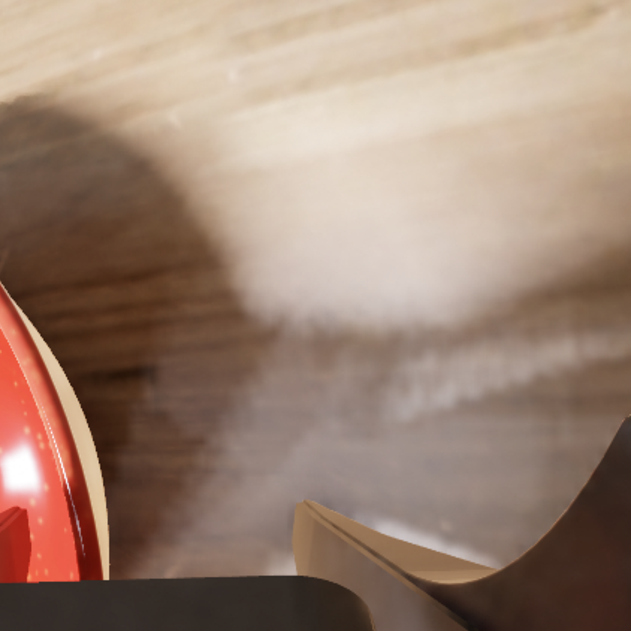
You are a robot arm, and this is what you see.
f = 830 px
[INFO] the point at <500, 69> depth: 15 centimeters.
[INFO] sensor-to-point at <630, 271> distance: 15 centimeters.
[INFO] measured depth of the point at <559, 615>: 7 centimeters.
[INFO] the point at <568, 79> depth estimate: 15 centimeters.
